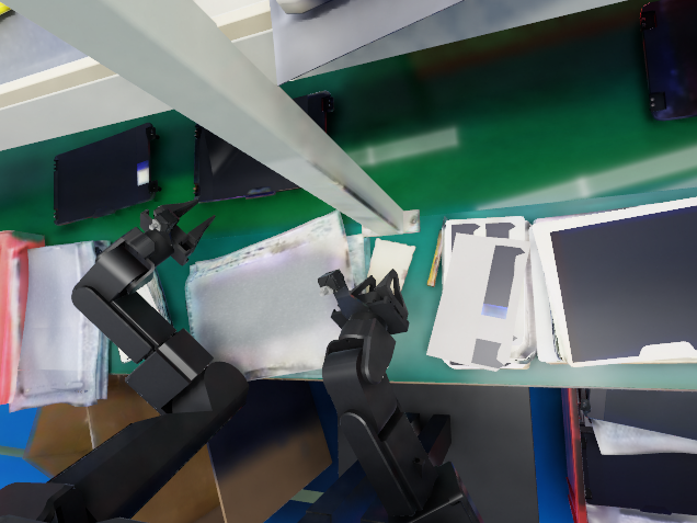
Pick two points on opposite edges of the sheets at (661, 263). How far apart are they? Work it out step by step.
Actual size ≈ 21.4 cm
Edges: (653, 204), (675, 358)
Size in pixels = √((675 - 653)² + (358 - 204)²) = 156 px
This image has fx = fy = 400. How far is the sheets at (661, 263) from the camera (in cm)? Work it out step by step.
Distance = focal length × actual size / size in pixels = 400 × 21.4 / 156 = 54.9 cm
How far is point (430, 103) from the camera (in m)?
0.752
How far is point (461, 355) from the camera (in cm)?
64.1
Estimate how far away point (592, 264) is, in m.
0.580
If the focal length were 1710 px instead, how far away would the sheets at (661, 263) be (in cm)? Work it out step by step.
Distance = focal length × actual size / size in pixels = 1710 × 21.4 / 156 = 234.6 cm
